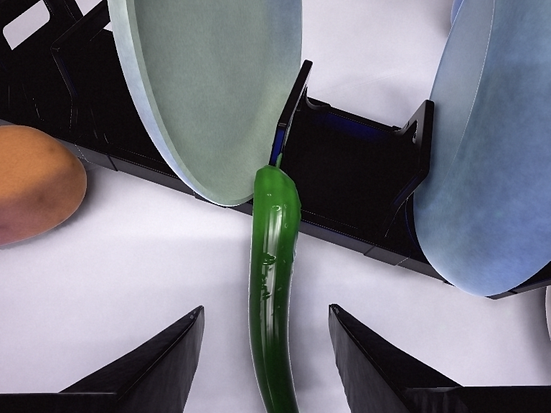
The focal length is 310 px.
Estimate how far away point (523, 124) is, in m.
0.094
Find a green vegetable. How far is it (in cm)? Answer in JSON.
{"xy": [280, 202], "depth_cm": 18.5}
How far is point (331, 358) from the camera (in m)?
0.194
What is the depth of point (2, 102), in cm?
22.2
